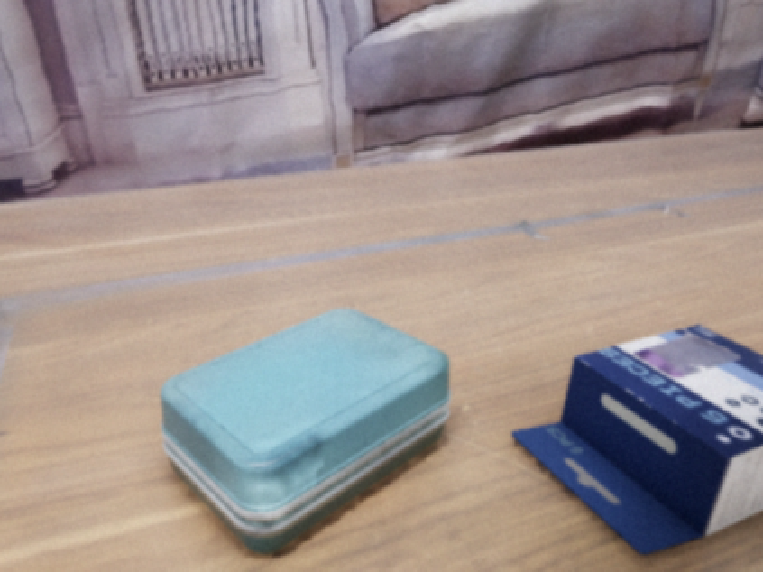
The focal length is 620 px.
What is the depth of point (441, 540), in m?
0.24
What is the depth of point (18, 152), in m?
0.67
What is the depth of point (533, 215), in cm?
61.6
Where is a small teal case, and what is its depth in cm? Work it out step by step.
Location: (354, 394)
Endpoints: (189, 488), (412, 335)
Apparent size = sqrt((412 - 189)^2 + (488 - 335)^2) = 270 px
Real size ≈ 12.2 cm
Distance = focal length * real size / apparent size = 620 * 12.2 / 270 = 28.0 cm
